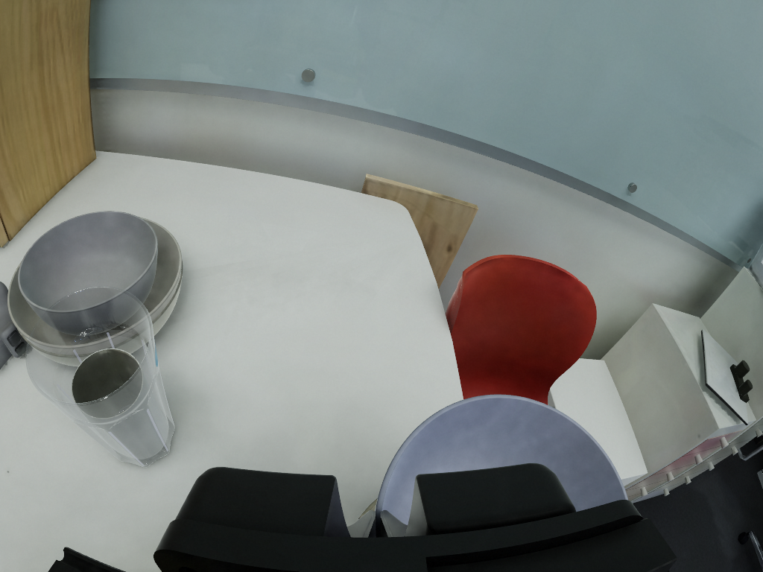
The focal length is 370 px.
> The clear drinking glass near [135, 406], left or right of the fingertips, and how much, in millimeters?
Left: 152 millimeters.
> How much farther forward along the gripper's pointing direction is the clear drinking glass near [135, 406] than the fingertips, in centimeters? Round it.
6 centimeters.
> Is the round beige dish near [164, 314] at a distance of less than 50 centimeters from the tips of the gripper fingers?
Yes.
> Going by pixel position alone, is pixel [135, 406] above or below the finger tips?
Above.
